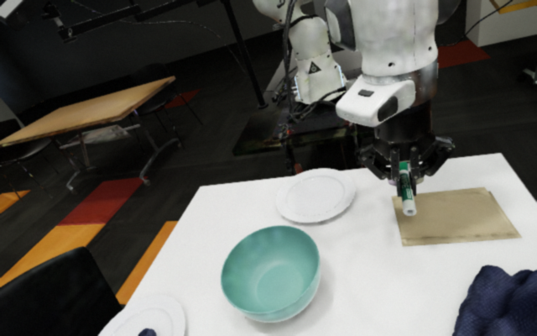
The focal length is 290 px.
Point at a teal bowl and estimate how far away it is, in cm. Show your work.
Pixel: (280, 261)
Edge pixels: (270, 226), (270, 322)
Apparent span = 322 - 226 = 96 px
True span ≈ 17.0 cm
Distance from the camera = focal length × true span / apparent span = 290 × 17.0 / 96 = 51.4 cm
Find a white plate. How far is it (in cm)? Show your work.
Pixel: (334, 190)
Edge pixels: (276, 205), (354, 185)
Apparent span = √((354 - 276)² + (205 - 185)²) = 81 px
True span ≈ 18.5 cm
Distance from the camera = focal length × true span / apparent span = 290 × 18.5 / 81 = 66.2 cm
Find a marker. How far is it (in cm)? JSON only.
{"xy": [409, 197], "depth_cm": 45.3}
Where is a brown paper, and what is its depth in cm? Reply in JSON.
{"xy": [456, 209], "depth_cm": 52.7}
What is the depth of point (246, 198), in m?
0.76
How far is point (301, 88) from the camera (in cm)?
94.4
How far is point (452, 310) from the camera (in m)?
0.40
